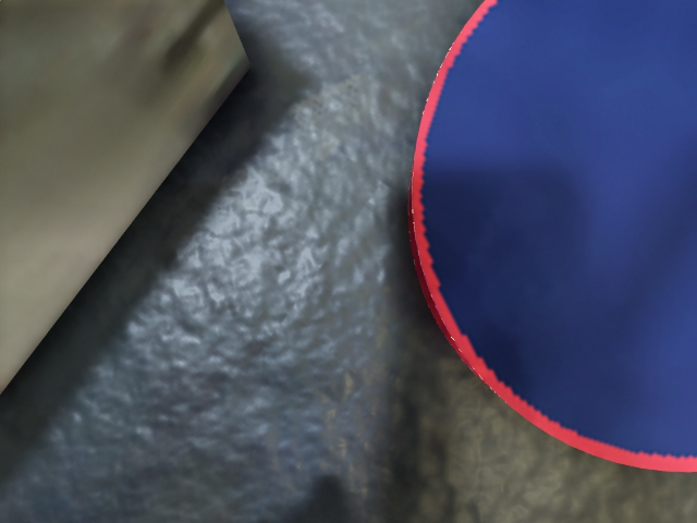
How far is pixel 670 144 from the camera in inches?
5.28

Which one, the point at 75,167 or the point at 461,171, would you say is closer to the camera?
the point at 75,167

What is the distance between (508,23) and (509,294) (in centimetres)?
4.6

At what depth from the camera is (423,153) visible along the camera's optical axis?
5.23 inches

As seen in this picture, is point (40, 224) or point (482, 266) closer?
point (40, 224)

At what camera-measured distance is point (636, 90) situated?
5.26 inches

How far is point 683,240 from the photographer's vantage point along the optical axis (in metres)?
0.135

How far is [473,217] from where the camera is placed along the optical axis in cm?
13.3

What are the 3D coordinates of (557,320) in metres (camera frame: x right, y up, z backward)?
(0.036, -0.010, -0.134)

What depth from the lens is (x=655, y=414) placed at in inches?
5.33

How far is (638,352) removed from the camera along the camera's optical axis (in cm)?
13.5

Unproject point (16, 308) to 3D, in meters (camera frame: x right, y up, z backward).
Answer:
(-0.055, -0.008, -0.130)

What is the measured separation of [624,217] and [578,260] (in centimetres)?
1.1

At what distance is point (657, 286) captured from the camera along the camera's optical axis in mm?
135

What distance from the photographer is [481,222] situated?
133 millimetres

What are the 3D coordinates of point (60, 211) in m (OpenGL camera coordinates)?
(-0.043, 0.007, -0.116)

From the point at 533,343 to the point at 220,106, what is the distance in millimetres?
78

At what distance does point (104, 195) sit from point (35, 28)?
5.8 centimetres

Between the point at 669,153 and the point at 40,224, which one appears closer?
the point at 40,224
